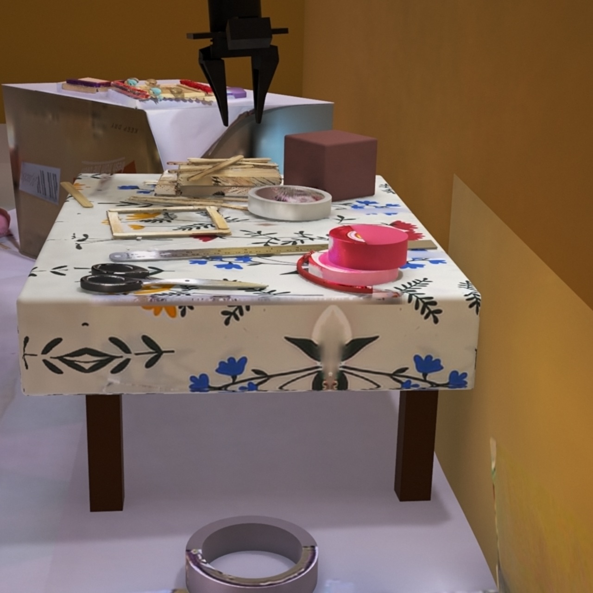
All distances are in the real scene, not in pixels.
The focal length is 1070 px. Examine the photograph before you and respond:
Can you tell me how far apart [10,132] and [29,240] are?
181 millimetres

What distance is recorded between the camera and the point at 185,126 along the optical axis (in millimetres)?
1521

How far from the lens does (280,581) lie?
0.824 m

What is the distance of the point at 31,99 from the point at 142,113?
27.6 cm

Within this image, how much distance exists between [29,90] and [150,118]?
29.1 cm

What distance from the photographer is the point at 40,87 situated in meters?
1.709

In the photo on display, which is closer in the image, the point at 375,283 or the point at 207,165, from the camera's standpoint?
the point at 375,283

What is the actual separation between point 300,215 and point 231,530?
38.5 cm

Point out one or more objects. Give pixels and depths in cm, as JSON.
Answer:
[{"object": "steel ruler", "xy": [151, 254], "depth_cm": 101.2}, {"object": "red ribbon roll", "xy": [350, 242], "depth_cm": 94.1}, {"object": "white tape roll", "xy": [287, 196], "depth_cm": 123.9}, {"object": "small brown box", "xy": [346, 167], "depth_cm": 124.8}]

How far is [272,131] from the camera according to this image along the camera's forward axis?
1596mm

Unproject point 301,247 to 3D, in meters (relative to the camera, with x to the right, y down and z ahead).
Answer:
(0.005, -0.049, 1.051)

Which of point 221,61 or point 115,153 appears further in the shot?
point 115,153

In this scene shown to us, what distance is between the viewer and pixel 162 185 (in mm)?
1250

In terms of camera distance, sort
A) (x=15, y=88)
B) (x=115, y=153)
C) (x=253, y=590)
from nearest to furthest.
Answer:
1. (x=253, y=590)
2. (x=115, y=153)
3. (x=15, y=88)

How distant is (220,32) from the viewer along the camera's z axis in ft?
3.682

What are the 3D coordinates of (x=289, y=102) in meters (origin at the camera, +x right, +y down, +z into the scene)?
(-0.011, -0.293, 1.613)

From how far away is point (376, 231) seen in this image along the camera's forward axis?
0.980m

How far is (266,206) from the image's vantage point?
1159 mm
